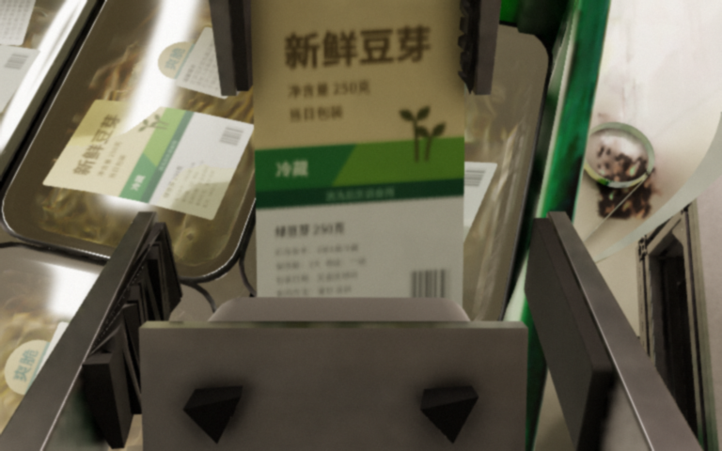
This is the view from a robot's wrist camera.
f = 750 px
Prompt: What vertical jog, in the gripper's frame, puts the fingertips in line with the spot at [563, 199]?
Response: 42 millimetres down

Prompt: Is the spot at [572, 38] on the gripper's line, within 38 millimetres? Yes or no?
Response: No

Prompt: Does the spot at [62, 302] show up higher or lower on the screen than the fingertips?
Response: Lower

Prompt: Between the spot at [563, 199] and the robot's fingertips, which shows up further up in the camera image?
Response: The spot at [563, 199]

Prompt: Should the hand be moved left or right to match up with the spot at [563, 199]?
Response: Right

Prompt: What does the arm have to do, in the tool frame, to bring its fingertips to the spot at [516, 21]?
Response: 86 millimetres to the right, 25 millimetres down, 269 millimetres forward

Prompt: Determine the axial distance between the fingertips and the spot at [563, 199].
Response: 100 millimetres

